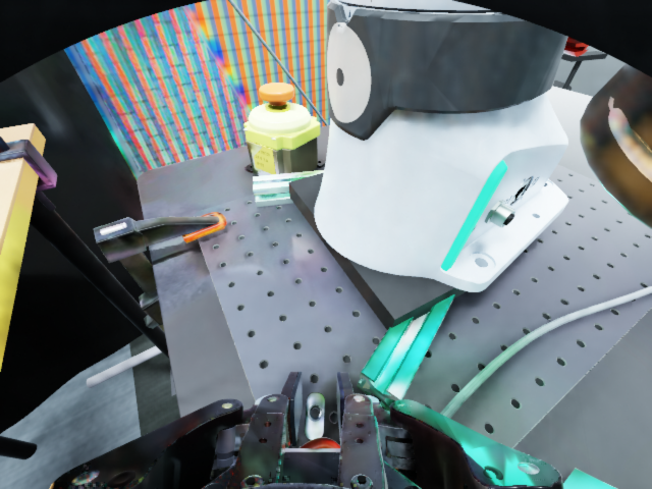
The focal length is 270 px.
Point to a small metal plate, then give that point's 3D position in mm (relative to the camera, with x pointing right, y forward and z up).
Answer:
[315, 400], at (-7, 167, -95)

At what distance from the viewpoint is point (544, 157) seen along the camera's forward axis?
7.14 inches

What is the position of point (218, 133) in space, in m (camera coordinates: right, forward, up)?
(-0.339, 0.861, 0.349)

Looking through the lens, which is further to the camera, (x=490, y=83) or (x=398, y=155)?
(x=398, y=155)

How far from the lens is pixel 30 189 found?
35.2cm

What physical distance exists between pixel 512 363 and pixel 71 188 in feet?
2.975

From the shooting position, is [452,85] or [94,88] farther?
[94,88]

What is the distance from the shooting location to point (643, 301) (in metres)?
0.220

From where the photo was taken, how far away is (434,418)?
0.101 m

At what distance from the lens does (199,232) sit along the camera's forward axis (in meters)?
0.258

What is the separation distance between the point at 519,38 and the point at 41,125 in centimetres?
83.6

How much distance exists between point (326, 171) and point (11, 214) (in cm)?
35.4

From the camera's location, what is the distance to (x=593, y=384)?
0.188m

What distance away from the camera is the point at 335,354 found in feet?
0.620

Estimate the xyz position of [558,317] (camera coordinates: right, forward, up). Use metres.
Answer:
(0.179, 0.210, -0.056)

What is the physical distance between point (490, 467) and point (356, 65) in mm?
158

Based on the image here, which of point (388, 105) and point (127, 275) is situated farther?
point (127, 275)

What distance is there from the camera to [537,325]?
205 mm
